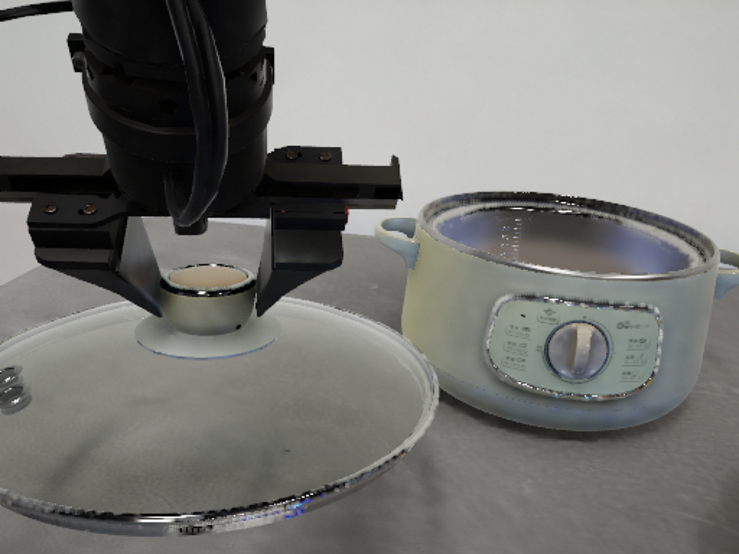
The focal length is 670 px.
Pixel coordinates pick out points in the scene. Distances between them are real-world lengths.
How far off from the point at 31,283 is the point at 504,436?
1.728ft

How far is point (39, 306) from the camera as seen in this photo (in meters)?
0.662

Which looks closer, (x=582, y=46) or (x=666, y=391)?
(x=666, y=391)

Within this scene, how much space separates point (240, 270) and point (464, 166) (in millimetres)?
618

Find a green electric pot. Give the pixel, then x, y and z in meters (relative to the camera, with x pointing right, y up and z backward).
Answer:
(513, 345), at (0.099, -0.047, -0.457)

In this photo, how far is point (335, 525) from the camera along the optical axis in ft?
1.302

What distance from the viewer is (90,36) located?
19.7 centimetres

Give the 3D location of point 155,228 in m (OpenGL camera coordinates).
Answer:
(-0.298, 0.067, -0.924)

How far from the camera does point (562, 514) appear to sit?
16.47 inches

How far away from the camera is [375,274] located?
2.633ft

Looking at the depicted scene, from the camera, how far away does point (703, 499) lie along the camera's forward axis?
44.0 cm

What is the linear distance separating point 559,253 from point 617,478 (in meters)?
0.256

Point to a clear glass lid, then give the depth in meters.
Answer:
[94,404], 0.270 meters

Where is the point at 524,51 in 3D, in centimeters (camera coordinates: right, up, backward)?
(19.8, 28.8, -84.7)

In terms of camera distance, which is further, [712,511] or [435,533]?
[712,511]

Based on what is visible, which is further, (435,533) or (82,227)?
(435,533)

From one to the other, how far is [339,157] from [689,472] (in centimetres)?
35.3

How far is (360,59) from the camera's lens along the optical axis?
0.875m

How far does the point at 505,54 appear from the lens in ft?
2.791
